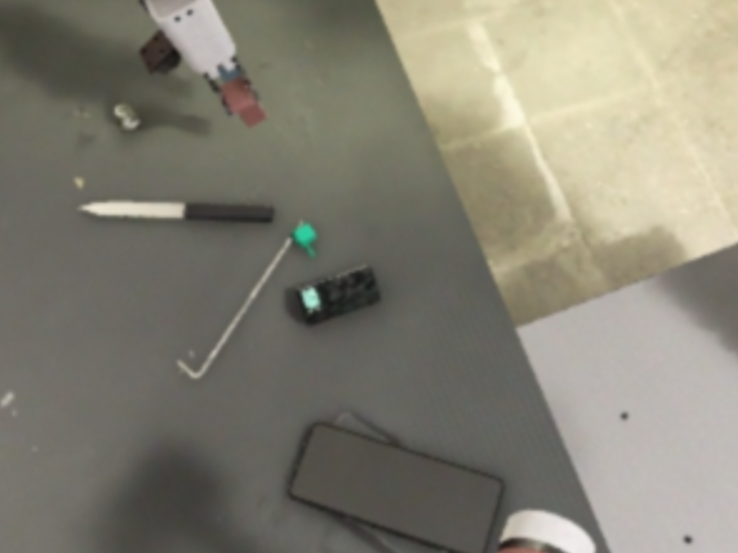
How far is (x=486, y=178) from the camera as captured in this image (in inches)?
81.63

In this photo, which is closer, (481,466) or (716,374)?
(481,466)

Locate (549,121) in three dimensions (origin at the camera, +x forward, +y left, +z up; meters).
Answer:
(2.128, -0.394, 0.339)

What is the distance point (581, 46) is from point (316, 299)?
1494 mm

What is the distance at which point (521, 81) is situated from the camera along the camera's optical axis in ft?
7.137

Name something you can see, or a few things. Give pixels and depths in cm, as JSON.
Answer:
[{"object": "serrated knife", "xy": [213, 208], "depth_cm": 99.5}, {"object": "dark grey phone", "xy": [466, 514], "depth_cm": 85.9}, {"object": "black rectangular block", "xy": [338, 296], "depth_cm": 93.1}]

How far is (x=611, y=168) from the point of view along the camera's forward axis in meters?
2.071

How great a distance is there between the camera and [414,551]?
85.8cm

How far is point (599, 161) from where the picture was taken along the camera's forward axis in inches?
81.90

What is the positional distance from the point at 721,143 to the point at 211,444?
60.95 inches

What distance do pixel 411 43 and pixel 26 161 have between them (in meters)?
1.339

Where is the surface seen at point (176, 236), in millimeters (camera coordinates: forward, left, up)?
(996, 192, 41)

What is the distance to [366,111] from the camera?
1051 millimetres

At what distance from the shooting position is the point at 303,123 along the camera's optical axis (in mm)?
1047

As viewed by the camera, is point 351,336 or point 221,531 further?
point 351,336

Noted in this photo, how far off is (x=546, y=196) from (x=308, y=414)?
1.249 metres

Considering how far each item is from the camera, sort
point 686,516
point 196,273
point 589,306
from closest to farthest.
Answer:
point 196,273, point 686,516, point 589,306

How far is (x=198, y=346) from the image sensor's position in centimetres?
94.6
